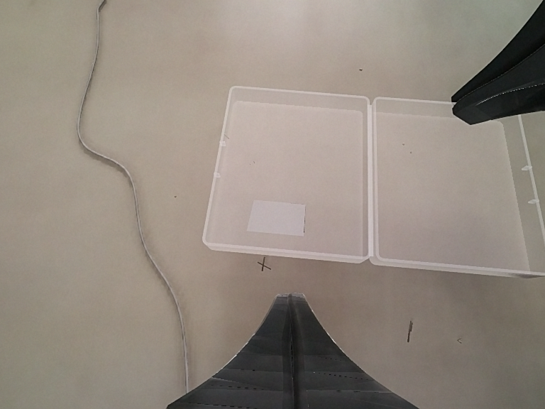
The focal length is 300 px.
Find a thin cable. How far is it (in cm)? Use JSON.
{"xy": [136, 209], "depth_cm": 22.1}
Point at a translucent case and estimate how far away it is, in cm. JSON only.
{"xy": [438, 202], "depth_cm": 18.6}
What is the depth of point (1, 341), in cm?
19.3
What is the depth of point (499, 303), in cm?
20.5
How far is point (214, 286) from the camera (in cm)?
20.6
